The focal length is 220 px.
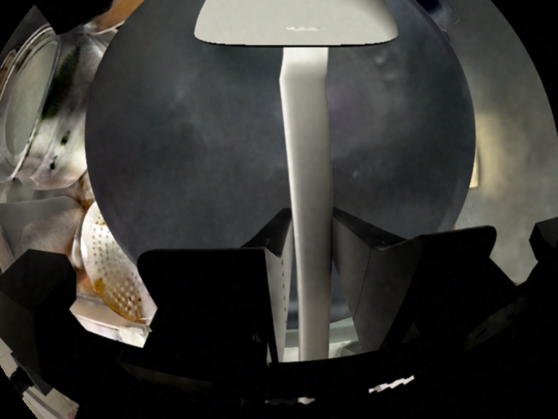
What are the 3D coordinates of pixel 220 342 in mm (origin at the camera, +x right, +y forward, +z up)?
(-12, 39, -28)

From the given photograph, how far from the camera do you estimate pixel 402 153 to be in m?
0.251

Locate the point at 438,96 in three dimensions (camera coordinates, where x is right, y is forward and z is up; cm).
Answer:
(20.5, 20.4, 14.5)

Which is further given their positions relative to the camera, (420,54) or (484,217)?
(484,217)

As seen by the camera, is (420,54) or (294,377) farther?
(420,54)

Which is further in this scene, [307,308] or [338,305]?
[338,305]

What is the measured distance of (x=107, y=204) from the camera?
0.588ft

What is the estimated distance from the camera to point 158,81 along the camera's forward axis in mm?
206

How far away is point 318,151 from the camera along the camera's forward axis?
8.6cm

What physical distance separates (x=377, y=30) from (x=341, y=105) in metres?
0.208

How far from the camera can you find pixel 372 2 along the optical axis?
0.068m

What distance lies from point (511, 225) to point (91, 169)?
1.915 ft

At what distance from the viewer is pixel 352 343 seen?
0.304 metres

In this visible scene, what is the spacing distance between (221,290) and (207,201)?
23.0cm

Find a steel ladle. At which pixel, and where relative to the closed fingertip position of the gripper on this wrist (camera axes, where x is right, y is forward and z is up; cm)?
(357, 23), offset (2.3, -4.2, 8.9)

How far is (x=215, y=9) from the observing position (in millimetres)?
77

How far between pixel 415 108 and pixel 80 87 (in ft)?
1.695

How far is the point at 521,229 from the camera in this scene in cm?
19.4
